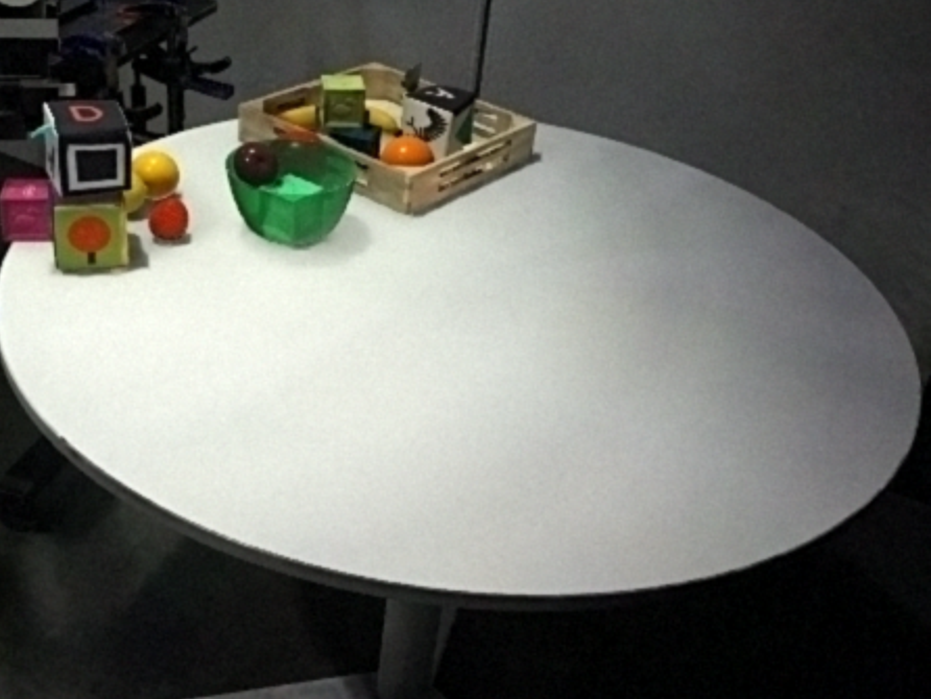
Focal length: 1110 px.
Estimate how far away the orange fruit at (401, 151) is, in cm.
137.6
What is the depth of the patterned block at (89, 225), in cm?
113.9
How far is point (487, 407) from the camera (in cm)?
104.7
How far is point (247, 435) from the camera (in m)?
0.982
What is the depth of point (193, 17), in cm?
181.3
